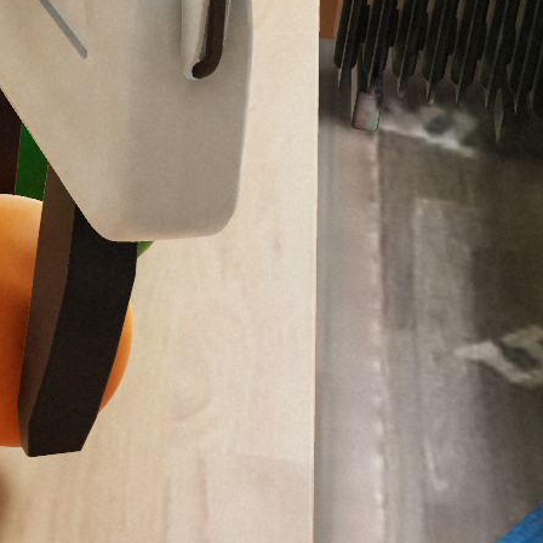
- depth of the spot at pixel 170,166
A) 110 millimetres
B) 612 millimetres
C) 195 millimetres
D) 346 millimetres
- B
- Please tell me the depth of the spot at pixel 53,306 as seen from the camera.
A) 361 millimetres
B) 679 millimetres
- B
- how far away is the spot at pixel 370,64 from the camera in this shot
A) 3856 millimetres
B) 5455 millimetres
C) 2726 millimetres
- C
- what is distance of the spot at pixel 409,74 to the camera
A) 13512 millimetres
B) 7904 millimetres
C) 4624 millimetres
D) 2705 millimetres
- D
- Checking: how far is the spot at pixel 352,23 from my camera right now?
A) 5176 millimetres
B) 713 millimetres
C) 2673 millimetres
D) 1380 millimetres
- C
